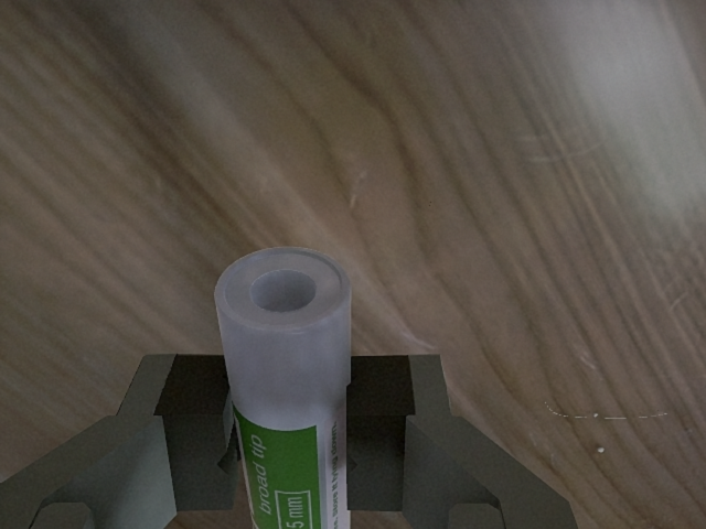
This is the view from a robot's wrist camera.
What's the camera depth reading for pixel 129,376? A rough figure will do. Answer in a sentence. I'd say 0.25 m.
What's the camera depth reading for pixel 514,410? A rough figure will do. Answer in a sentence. I'd say 0.26 m.
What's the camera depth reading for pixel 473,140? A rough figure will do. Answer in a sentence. I'd say 0.20 m.
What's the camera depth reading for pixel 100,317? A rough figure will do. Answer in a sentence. I'd say 0.24 m.
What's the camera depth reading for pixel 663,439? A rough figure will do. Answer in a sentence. I'd say 0.27 m.
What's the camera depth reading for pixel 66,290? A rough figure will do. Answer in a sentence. I'd say 0.23 m.
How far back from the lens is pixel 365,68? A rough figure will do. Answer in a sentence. Its depth is about 0.19 m.
